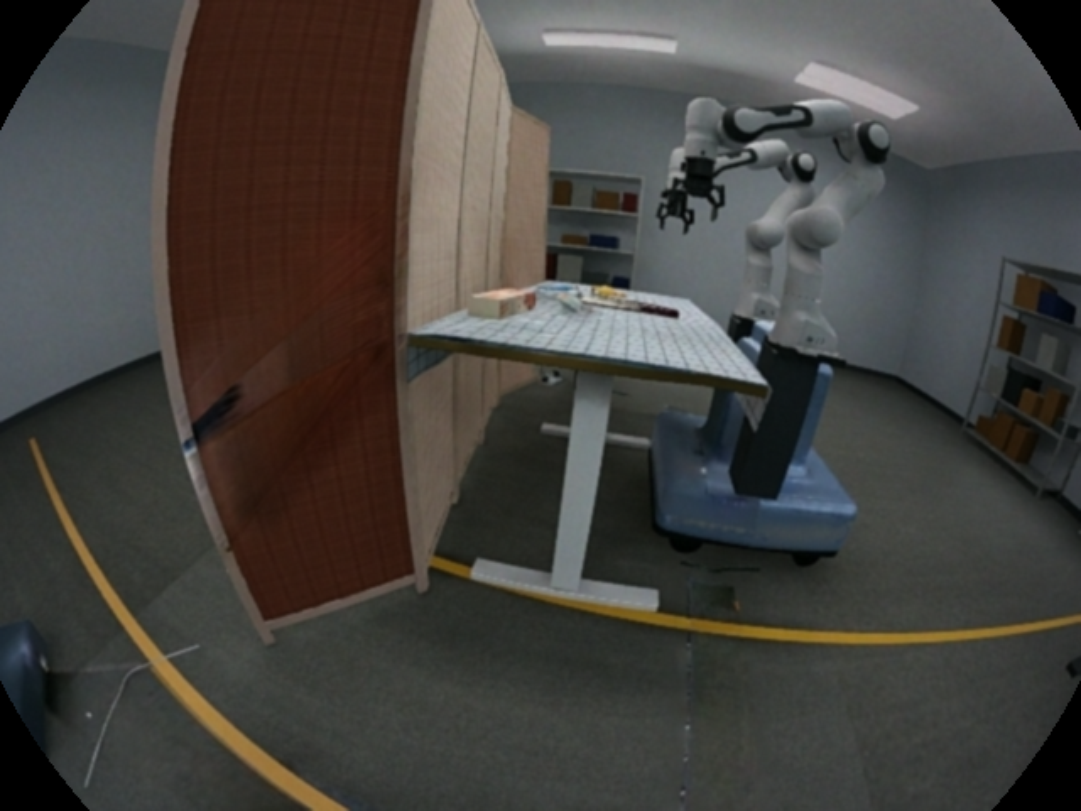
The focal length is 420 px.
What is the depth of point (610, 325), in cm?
103.1
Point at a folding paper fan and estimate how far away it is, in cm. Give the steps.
Pixel: (639, 306)
Edges: (585, 297), (678, 315)
Size in the image = √((678 - 585)² + (315 - 297)²) = 95 px
Physical size ≈ 31.2 cm
Depth = focal length · physical size / size in the image = 420 · 31.2 / 95 = 137.9 cm
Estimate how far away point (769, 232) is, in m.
1.226
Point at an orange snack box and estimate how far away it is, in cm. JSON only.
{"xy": [519, 303], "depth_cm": 104.6}
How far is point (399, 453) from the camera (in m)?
0.919
